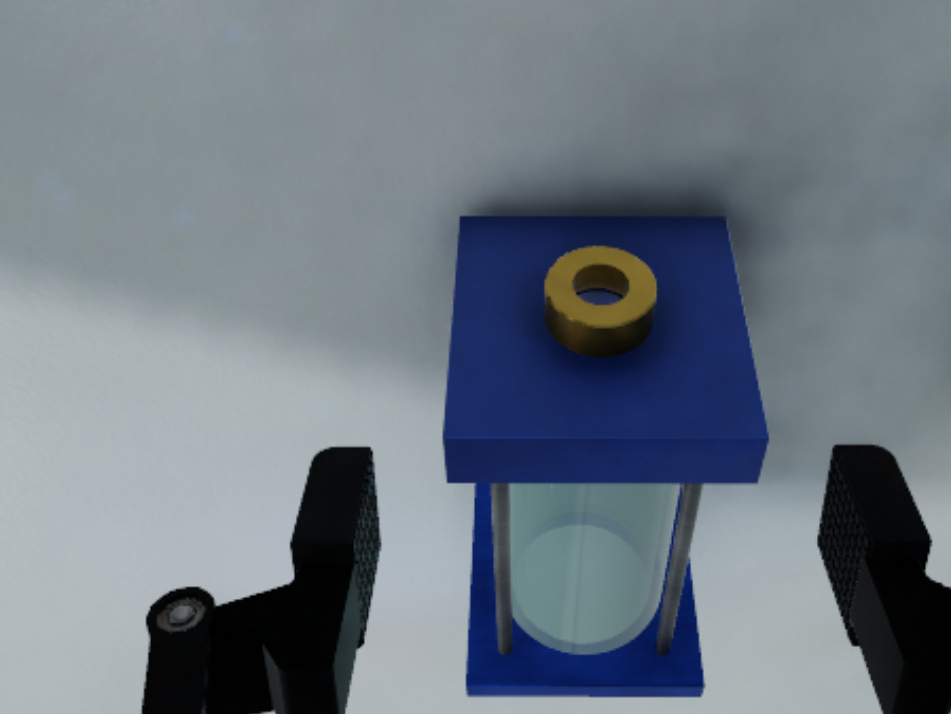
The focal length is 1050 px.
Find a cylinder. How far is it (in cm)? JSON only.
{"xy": [572, 409], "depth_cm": 15.0}
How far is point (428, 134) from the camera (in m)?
0.169
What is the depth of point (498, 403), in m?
0.151
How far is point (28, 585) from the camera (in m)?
0.269
